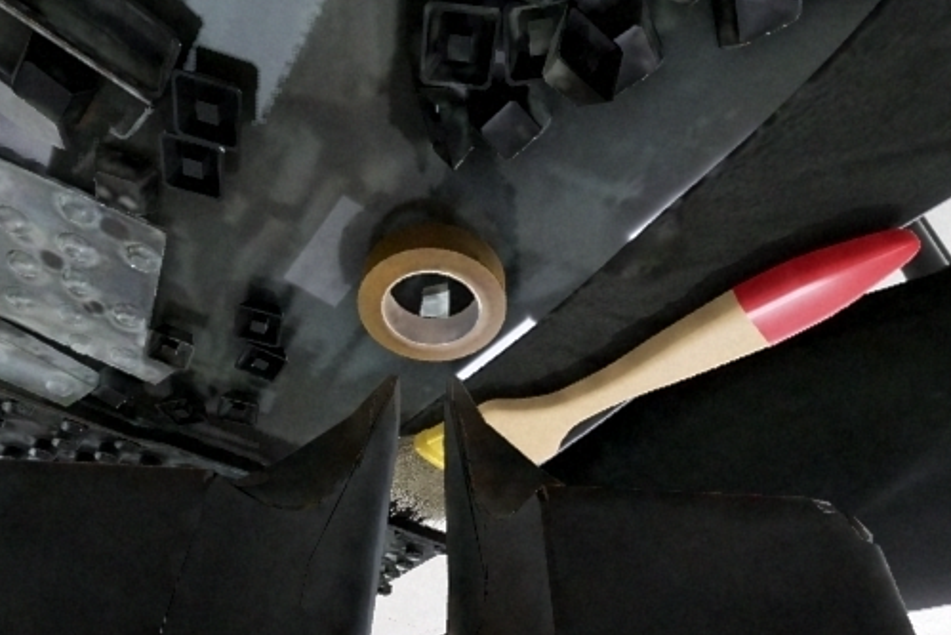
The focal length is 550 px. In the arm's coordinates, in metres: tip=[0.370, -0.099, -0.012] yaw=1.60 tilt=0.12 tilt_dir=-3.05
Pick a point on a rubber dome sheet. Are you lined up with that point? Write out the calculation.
Rubber dome sheet: at (92, 283)
Spot straight below the gripper: (430, 258)
Gap right in the image ≈ -0.125 m
Gap up in the image ≈ -0.025 m
Image right, in the arm's axes = (cos(yaw), sin(yaw)) = (cos(1.60), sin(1.60)) = (-0.029, 1.000)
Image up, in the arm's axes = (-sin(yaw), cos(yaw)) = (-1.000, -0.029)
Move = gap right × image right + gap up × image up = -0.125 × (-0.029, 1.000) + (-0.025) × (-1.000, -0.029) = (0.029, -0.124) m
Goal = tip + move = (0.370, -0.099) + (0.029, -0.124) = (0.399, -0.223) m
Length of the move = √(0.029² + (-0.124)²) = 0.127 m
Lined up (within 0.02 m)? 0.127 ≥ 0.02, so no
